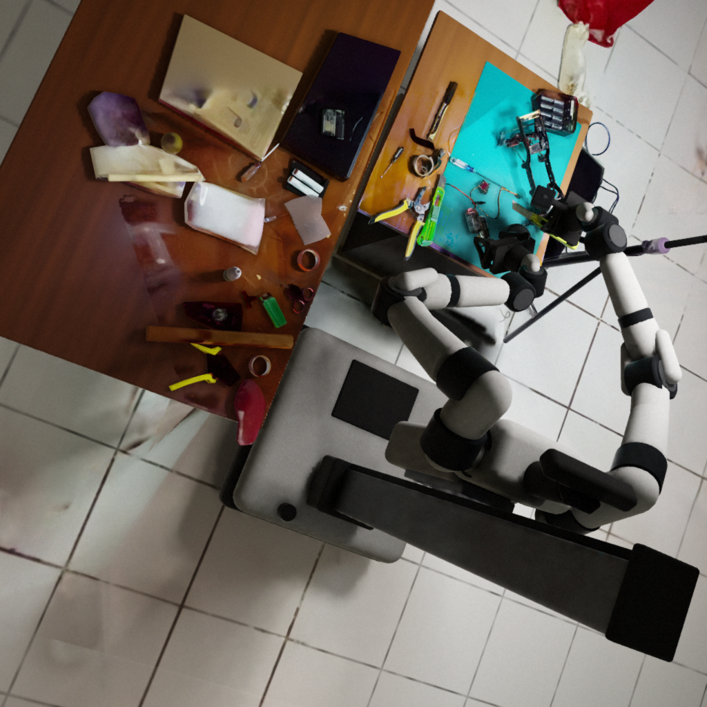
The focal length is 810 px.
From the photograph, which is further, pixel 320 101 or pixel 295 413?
pixel 295 413

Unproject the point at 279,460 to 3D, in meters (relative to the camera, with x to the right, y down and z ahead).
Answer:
(-0.175, 0.253, 1.923)

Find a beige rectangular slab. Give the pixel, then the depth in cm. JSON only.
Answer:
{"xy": [210, 97], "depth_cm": 162.2}

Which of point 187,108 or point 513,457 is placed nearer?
point 513,457

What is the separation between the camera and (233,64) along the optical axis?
164.2 centimetres

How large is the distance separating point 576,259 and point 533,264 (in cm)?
53.3

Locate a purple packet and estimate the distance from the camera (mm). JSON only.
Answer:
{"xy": [105, 110], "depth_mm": 1536}

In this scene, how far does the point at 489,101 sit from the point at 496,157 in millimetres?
129

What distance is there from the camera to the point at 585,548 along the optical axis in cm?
113.1

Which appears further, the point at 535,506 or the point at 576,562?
the point at 535,506

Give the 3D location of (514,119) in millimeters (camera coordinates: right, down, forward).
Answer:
(378, -552, 1918)

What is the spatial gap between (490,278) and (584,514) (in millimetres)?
472

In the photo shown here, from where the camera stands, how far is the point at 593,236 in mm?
1580

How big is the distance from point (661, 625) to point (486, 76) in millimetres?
1302

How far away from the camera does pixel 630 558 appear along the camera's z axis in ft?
3.438

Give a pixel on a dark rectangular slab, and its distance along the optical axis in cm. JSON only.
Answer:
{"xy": [342, 88], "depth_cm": 172.4}

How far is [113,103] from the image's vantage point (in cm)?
154.2

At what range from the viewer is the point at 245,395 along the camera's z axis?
1643 millimetres

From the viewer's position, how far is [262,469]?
75.13 inches

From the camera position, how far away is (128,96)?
61.50 inches
